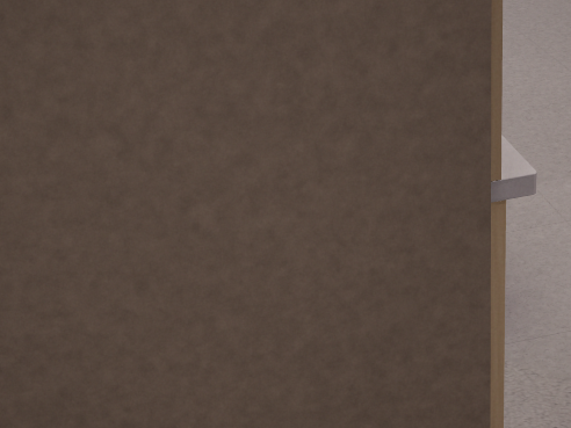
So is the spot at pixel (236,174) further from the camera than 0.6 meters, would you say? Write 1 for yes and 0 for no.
1
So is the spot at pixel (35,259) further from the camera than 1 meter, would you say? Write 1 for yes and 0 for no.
0
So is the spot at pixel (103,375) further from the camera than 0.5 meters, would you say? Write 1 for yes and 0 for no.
1
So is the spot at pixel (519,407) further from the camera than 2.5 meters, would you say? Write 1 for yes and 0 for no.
0
